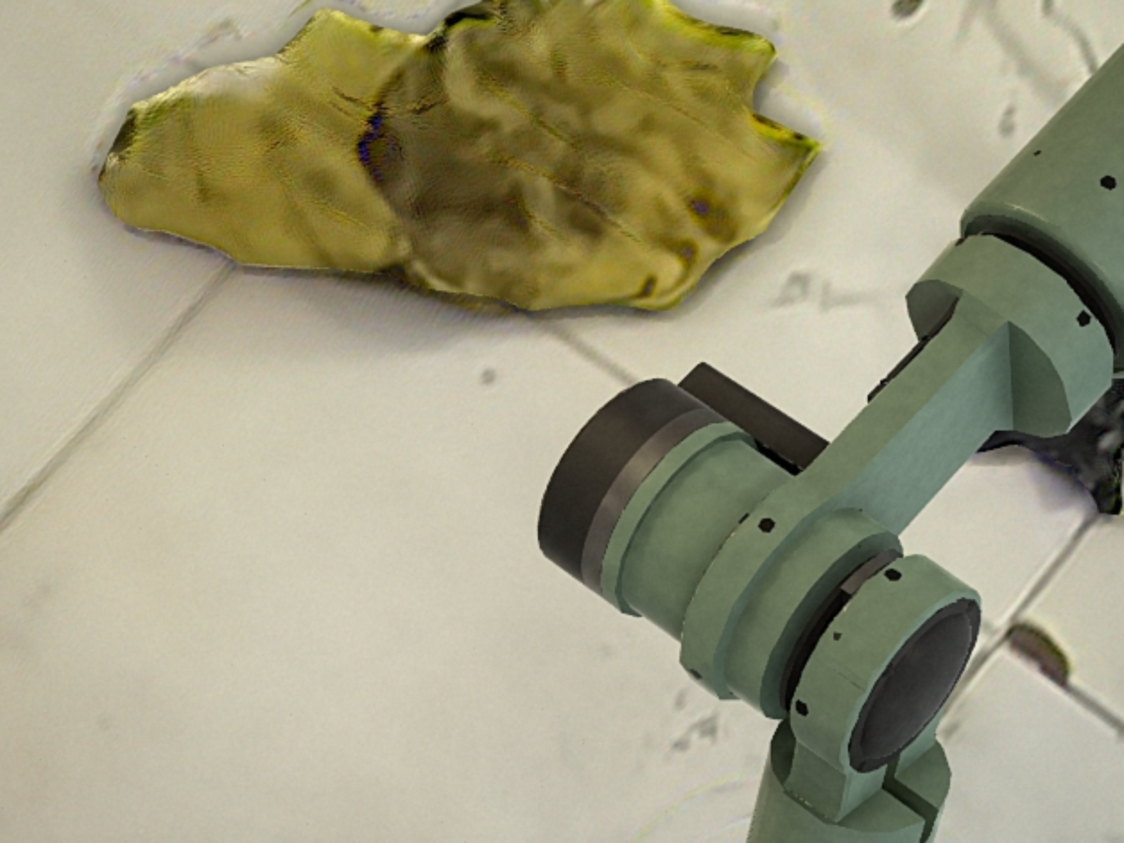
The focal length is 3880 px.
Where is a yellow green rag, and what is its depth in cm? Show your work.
Position in the image: (549, 198)
Opposite edges: (185, 79), (802, 175)
Size in pixels = sqrt((802 - 185)^2 + (175 - 79)^2) = 624 px
Physical size: about 30.3 cm
Depth = focal length * physical size / size in pixels = 3880 * 30.3 / 624 = 188.4 cm
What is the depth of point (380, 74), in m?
1.89
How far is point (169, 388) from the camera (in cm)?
183.7
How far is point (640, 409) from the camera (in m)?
0.98
